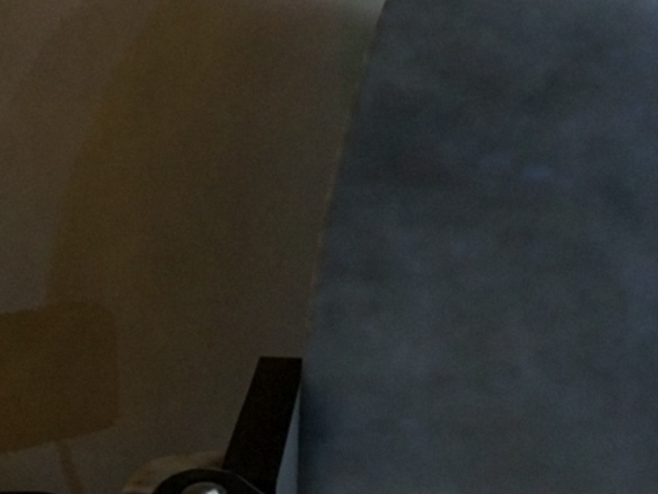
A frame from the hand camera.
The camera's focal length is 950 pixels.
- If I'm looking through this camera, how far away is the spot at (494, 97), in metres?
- The camera is 0.142 metres from the spot at (494, 97).
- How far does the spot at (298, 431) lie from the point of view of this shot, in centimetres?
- Its depth is about 14.4 centimetres.
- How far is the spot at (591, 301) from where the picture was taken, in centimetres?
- Estimated at 13.6 centimetres.
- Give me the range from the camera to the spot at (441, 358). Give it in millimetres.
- Looks like 137 millimetres.
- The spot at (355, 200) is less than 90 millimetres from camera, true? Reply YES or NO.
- NO
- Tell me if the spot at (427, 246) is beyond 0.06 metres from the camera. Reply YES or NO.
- YES
